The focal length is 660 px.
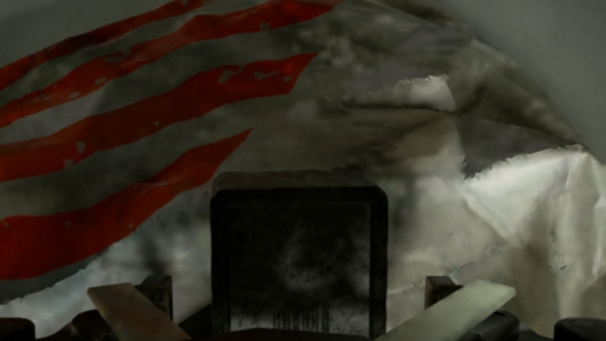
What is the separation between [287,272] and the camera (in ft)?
0.588

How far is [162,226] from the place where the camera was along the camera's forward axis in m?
0.205

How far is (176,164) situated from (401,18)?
0.132 meters

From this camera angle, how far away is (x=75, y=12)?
17.30 inches

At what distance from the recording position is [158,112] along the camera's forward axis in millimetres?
255

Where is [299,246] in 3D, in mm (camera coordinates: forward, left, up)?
(179, 1, -21)

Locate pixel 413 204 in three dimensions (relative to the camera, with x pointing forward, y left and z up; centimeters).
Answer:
(21.5, -3.6, -1.1)

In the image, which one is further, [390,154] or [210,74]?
[210,74]

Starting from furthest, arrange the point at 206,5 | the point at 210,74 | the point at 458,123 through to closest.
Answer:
the point at 206,5 → the point at 210,74 → the point at 458,123

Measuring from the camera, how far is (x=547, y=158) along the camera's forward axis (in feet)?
0.711

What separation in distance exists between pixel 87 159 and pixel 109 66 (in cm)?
6.1

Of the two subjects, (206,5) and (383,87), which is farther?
(206,5)

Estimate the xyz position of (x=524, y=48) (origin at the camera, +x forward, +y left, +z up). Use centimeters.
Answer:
(31.9, -10.8, 5.9)

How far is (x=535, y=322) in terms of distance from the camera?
208mm

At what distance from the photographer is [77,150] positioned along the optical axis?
0.240 m

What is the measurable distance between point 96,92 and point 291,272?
0.134 meters

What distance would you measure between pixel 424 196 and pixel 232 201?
0.073 m

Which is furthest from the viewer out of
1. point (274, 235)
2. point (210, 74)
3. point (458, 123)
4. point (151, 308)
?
point (210, 74)

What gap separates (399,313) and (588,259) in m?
0.070

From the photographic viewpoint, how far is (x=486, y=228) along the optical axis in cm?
22.6

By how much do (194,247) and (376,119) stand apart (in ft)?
0.270

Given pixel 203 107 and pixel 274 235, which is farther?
pixel 203 107

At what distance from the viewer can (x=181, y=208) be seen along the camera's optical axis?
0.672ft
